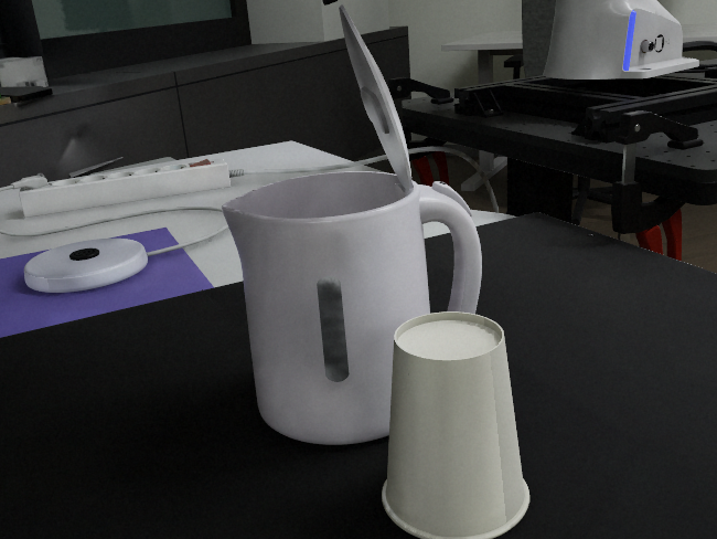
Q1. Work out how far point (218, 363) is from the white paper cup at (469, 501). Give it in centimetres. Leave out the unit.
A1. 29.1

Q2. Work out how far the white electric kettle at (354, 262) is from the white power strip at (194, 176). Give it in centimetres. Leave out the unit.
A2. 82.5

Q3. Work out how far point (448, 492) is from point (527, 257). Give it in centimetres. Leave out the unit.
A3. 44.7

